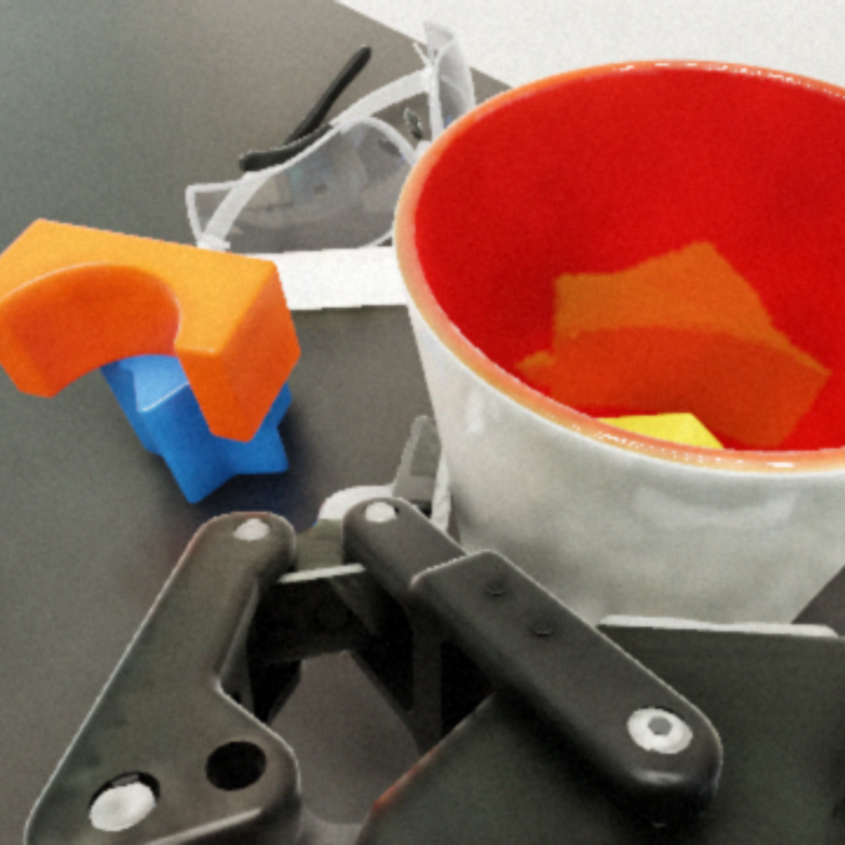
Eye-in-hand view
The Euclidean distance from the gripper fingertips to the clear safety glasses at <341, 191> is 5.5 inches.
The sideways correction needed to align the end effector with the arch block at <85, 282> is 4.7 inches to the left.
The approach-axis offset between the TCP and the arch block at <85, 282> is 0.3 inches.
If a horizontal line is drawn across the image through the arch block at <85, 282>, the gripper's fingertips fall below it.
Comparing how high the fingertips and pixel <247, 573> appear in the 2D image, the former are higher.
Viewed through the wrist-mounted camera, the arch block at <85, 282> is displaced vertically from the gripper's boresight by 1.3 inches up.
